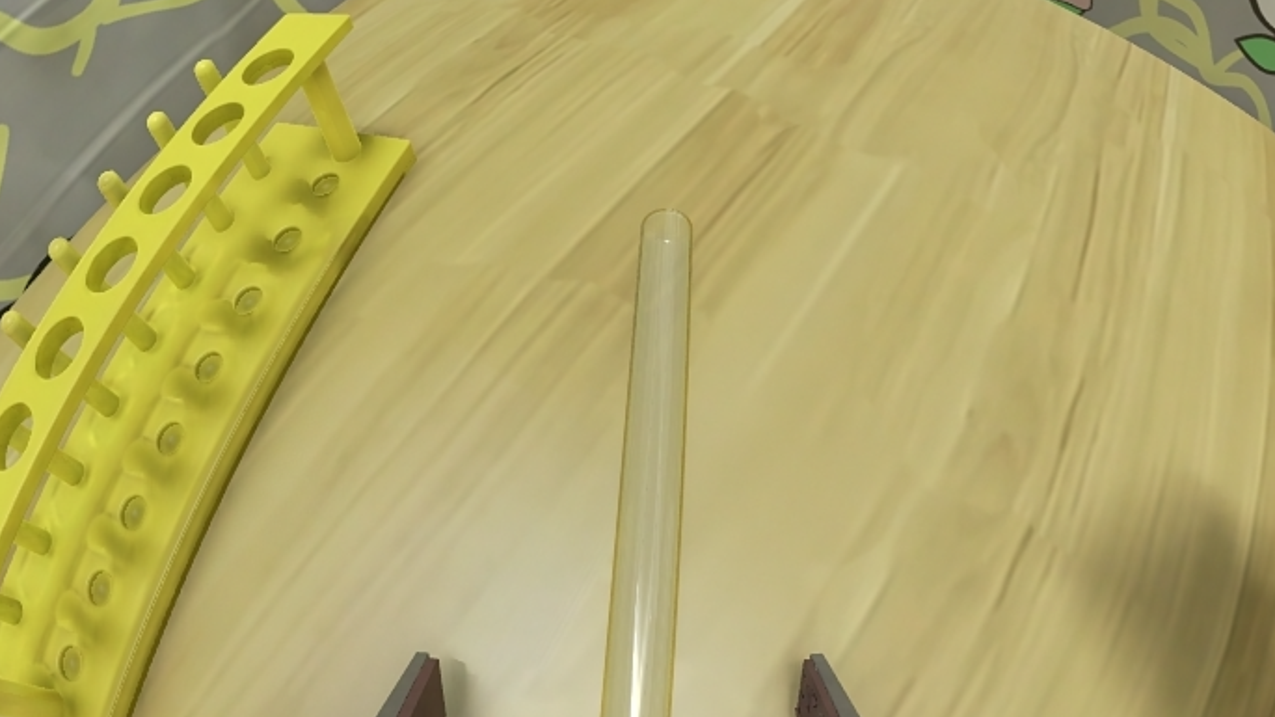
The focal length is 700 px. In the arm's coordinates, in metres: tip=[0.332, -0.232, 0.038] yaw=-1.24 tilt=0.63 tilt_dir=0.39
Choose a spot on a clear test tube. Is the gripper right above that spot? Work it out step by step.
Clear test tube: at (652, 537)
Going straight down, the gripper lands at: (619, 695)
Gap right in the image ≈ 0.010 m
Gap up in the image ≈ 0.044 m
Image right, in the arm's axes = (cos(yaw), sin(yaw)) = (cos(-1.24), sin(-1.24)) = (0.325, -0.946)
Image up, in the arm's axes = (-sin(yaw), cos(yaw)) = (0.946, 0.325)
Move = gap right × image right + gap up × image up = 0.010 × (0.325, -0.946) + 0.044 × (0.946, 0.325) = (0.045, 0.005) m
Goal = tip + move = (0.332, -0.232) + (0.045, 0.005) = (0.377, -0.227) m
Distance to move = √(0.045² + 0.005²) = 0.045 m
Lined up (within 0.02 m)? 0.045 ≥ 0.02, so no
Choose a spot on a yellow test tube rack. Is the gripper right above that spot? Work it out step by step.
Yellow test tube rack: at (125, 580)
Going straight down, the gripper lands at: (619, 695)
Gap right in the image ≈ -0.174 m
Gap up in the image ≈ 0.022 m
Image right, in the arm's axes = (cos(yaw), sin(yaw)) = (cos(-1.24), sin(-1.24)) = (0.325, -0.946)
Image up, in the arm's axes = (-sin(yaw), cos(yaw)) = (0.946, 0.325)
Move = gap right × image right + gap up × image up = -0.174 × (0.325, -0.946) + 0.022 × (0.946, 0.325) = (-0.036, 0.172) m
Goal = tip + move = (0.332, -0.232) + (-0.036, 0.172) = (0.296, -0.060) m
Distance to move = √((-0.036)² + 0.172²) = 0.176 m
Lined up (within 0.02 m)? 0.176 ≥ 0.02, so no
